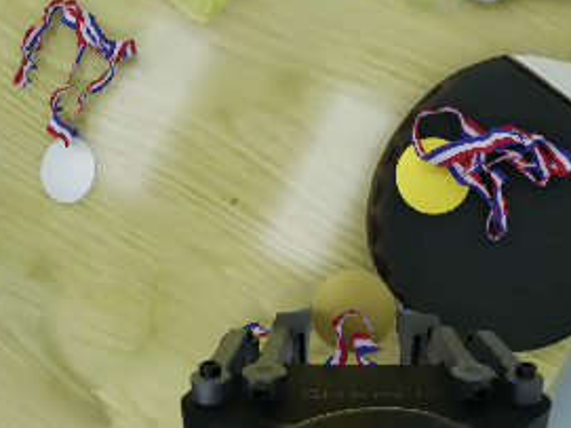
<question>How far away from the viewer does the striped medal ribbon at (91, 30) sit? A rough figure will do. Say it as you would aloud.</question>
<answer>Twenty-eight centimetres</answer>
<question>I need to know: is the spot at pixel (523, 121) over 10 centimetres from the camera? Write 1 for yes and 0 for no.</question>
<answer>1</answer>
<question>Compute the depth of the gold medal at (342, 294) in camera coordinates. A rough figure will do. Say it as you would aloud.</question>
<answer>Twenty-three centimetres</answer>
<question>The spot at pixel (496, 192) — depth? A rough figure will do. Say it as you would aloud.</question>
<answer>Twenty-four centimetres</answer>
